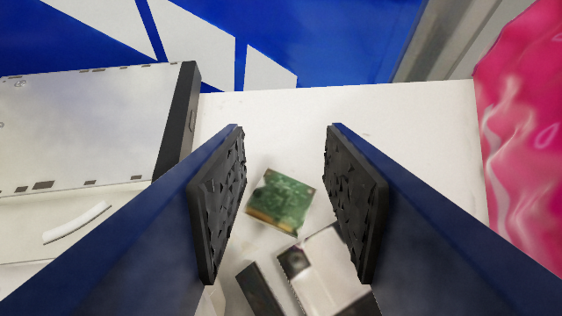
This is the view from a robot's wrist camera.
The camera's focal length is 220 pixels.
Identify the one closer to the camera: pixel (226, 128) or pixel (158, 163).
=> pixel (226, 128)
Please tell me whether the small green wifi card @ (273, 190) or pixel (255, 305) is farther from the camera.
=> small green wifi card @ (273, 190)
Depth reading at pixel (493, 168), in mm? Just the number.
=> 104
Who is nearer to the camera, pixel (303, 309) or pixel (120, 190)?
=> pixel (303, 309)
